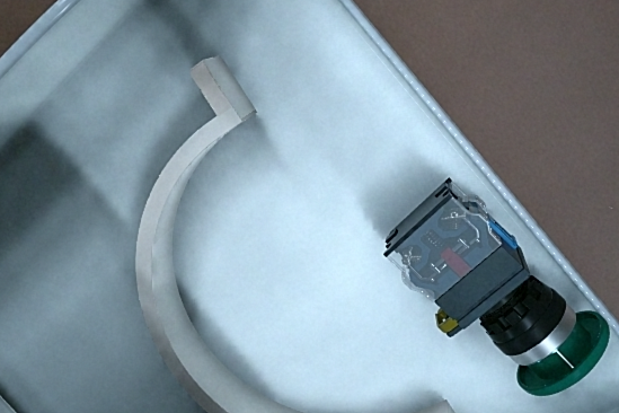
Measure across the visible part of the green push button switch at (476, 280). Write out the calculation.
Actual size ≈ 8.0 cm
Opposite edges: (409, 214), (579, 380)
Size in the image = √((579 − 409)² + (380 − 214)²) = 238 px
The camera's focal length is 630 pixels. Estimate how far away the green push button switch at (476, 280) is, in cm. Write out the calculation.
Depth = focal length × actual size / size in the image = 630 × 8.0 / 238 = 21.2 cm
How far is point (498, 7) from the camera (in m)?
0.308
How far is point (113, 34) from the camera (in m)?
0.256
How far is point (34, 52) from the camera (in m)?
0.210
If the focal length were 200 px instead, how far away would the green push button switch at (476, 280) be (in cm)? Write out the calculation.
Depth = focal length × actual size / size in the image = 200 × 8.0 / 238 = 6.7 cm
